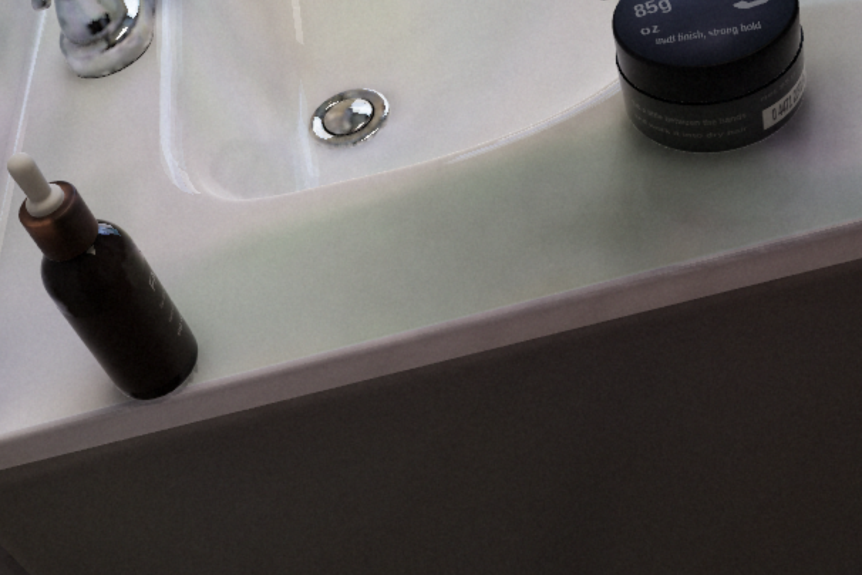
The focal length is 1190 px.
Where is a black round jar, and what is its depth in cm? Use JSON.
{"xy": [763, 106], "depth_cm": 46.4}
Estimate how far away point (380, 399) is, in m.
0.493
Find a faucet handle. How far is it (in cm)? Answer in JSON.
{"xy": [97, 16], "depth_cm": 64.2}
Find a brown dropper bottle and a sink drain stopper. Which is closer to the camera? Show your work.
Brown dropper bottle: pixel (103, 278), depth ~ 43.5 cm
Sink drain stopper: pixel (354, 114), depth ~ 77.3 cm
Comparison: 43.5 < 77.3
Closer: brown dropper bottle
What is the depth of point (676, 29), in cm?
47.0
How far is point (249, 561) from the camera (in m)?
0.569
